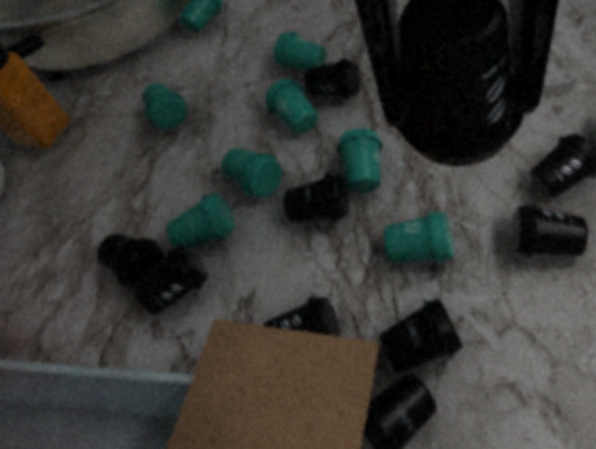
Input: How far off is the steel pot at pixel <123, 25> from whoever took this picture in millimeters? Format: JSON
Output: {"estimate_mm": 559}
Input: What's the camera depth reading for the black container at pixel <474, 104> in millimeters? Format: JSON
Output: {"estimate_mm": 132}
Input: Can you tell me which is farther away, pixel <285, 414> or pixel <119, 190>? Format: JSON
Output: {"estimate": "pixel <119, 190>"}
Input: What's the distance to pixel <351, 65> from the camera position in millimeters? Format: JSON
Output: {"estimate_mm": 472}
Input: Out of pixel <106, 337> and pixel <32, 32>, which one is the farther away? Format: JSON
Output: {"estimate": "pixel <32, 32>"}
